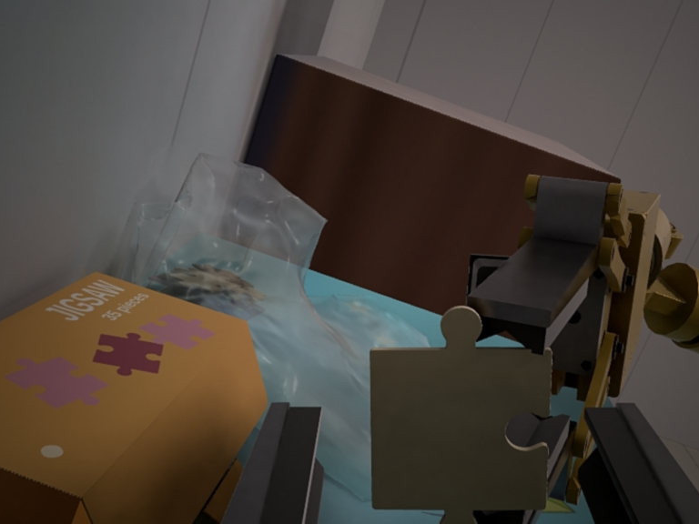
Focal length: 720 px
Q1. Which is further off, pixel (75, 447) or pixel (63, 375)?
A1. The farther one is pixel (63, 375).

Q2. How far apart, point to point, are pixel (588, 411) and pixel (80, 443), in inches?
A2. Approximately 10.1 in.

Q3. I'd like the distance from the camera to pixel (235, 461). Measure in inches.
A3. About 17.6 in.

